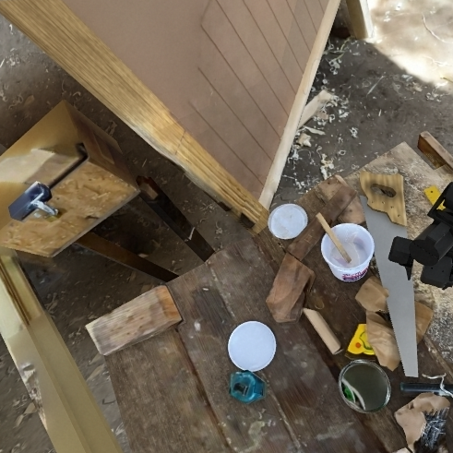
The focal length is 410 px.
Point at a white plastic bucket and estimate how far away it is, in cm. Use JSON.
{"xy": [359, 245], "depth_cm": 104.7}
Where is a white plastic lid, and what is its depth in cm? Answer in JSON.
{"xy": [292, 216], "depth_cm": 117.3}
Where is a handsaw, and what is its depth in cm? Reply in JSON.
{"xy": [400, 290], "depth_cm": 97.4}
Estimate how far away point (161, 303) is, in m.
1.127
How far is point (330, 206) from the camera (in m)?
1.103
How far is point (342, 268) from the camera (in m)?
0.953
